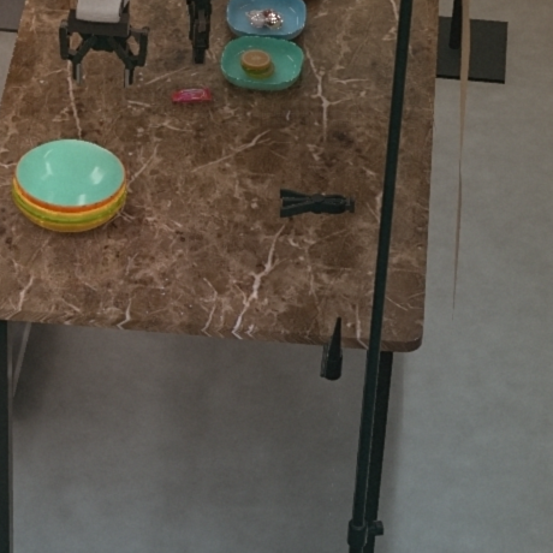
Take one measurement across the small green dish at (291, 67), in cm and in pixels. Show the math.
Physical span ~ 13.4 cm
Opposite edges: (221, 59), (301, 67)
Span in pixels = sqrt((301 - 221)**2 + (67 - 59)**2) = 80 px
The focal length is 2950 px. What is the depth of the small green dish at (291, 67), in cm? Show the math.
Depth = focal length * physical span / span in pixels = 2950 * 13.4 / 80 = 494.1 cm
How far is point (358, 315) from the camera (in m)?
4.396
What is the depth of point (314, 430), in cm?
530.1
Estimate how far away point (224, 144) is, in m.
4.728
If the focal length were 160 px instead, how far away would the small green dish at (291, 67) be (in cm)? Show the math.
Depth = focal length * physical span / span in pixels = 160 * 13.4 / 80 = 26.8 cm
